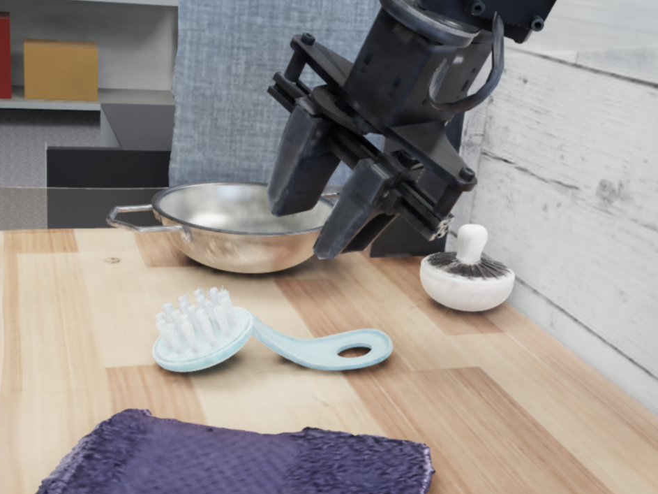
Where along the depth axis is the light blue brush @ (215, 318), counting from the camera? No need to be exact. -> 34 cm
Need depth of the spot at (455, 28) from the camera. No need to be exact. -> 32 cm
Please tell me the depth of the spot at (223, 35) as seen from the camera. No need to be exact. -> 51 cm
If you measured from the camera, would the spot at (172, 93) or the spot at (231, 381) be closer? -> the spot at (231, 381)
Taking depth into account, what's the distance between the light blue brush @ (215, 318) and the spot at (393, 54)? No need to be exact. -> 12 cm
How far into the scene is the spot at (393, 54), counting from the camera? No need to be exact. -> 33 cm
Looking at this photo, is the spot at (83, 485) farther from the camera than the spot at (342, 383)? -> no
